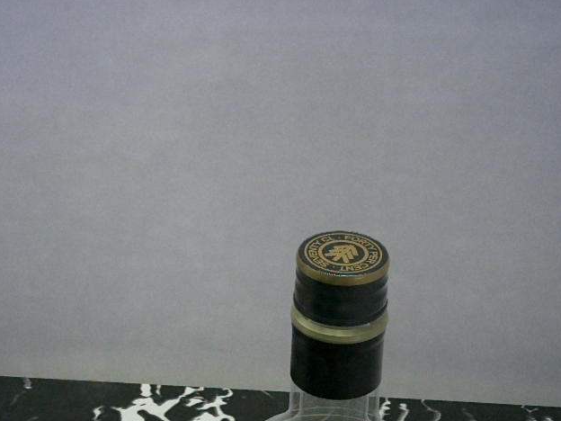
**Estimate depth: the spot at pixel x=279, y=209. [cm] Answer in JSON.**
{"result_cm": 95.1}

**I'd like to know the distance between the spot at pixel x=289, y=111 and the spot at pixel x=8, y=249. [cm] Answer in JSON.**
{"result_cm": 16.4}

**Estimate the distance between the camera and the spot at pixel x=163, y=49. [cm] Answer in JSON.**
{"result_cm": 90.7}

**What's the camera depth reading for the spot at pixel x=8, y=249? [cm] Answer in JSON.**
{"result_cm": 97.0}

